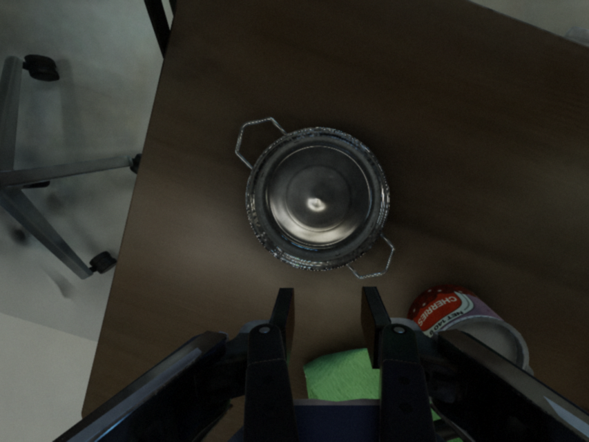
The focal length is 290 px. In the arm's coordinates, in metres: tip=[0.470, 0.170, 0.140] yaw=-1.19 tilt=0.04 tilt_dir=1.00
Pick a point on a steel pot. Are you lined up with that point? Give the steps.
Steel pot: pixel (294, 186)
Spot straight below the gripper: (327, 268)
Error right in the image ≈ -0.026 m
Error up in the image ≈ 0.058 m
Image right, in the arm's axes = (cos(yaw), sin(yaw)) = (cos(-1.19), sin(-1.19)) = (0.372, -0.928)
Image up, in the arm's axes = (-sin(yaw), cos(yaw)) = (0.928, 0.372)
Move = error right · image right + error up · image up = -0.026 · (0.372, -0.928) + 0.058 · (0.928, 0.372) = (0.044, 0.046) m
Target = tip + move = (0.470, 0.170) + (0.044, 0.046) = (0.514, 0.216) m
Length of the move = √(0.044² + 0.046²) = 0.064 m
Lined up (within 0.02 m)? 0.064 ≥ 0.02, so no
